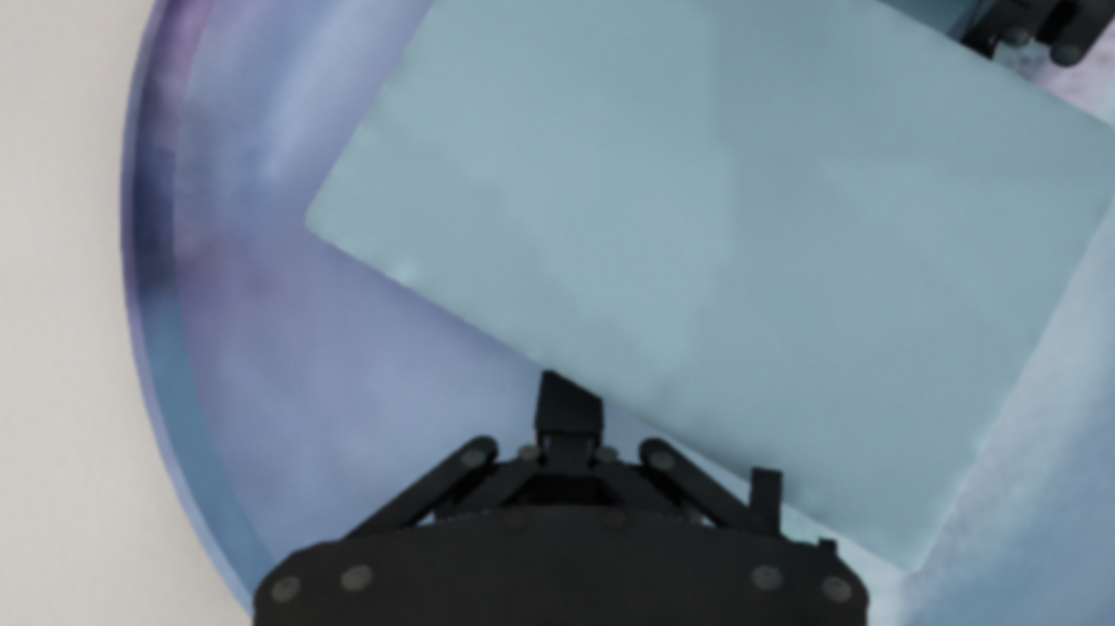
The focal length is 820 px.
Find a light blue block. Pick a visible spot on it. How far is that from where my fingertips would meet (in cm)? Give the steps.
Where the fingertips would meet: at (571, 395), depth ≈ 18.2 cm
Light blue block: at (836, 287), depth ≈ 15.7 cm
Ahead = object depth - fingertip depth = 15.7 - 18.2 = -2.5 cm
Right of the fingertips ≈ 5.1 cm
Down from the fingertips ≈ -2.3 cm
Total distance = √(ahead² + right² + down²) = √((-2.5)² + 5.1² + (-2.3)²) = 6.1 cm
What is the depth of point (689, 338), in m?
0.156
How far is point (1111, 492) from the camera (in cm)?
17.8
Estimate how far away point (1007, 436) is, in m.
0.188
